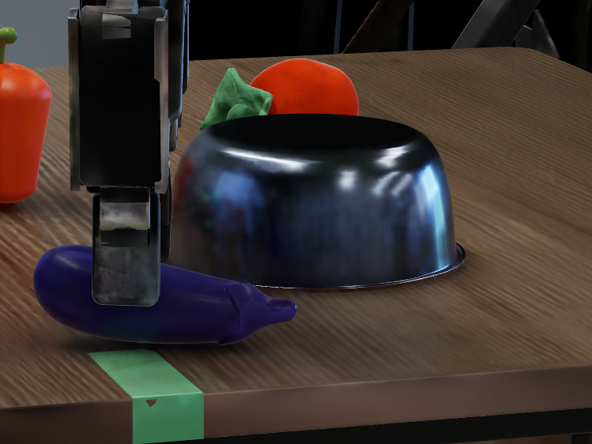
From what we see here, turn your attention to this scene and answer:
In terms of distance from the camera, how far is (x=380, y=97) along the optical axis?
1.60m

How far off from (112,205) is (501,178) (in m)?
0.38

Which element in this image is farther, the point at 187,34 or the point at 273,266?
the point at 273,266

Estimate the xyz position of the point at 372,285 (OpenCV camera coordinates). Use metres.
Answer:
(0.028, 0.023, 1.211)

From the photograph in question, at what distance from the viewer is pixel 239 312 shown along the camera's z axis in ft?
3.67

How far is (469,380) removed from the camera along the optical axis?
1.10 m

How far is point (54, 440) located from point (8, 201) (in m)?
0.30

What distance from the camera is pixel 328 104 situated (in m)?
1.43

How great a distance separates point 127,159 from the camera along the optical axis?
41.45 inches

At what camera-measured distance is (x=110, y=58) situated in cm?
104.1

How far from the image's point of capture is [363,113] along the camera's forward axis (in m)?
1.56

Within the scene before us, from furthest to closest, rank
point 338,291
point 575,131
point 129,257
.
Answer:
point 575,131, point 338,291, point 129,257

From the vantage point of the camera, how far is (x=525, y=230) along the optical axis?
4.313 ft

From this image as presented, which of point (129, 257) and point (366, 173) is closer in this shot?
point (129, 257)

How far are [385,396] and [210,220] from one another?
157 mm

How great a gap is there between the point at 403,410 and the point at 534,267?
0.17 m

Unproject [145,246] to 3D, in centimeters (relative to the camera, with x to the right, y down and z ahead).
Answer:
(-5.0, 0.8, 108.5)
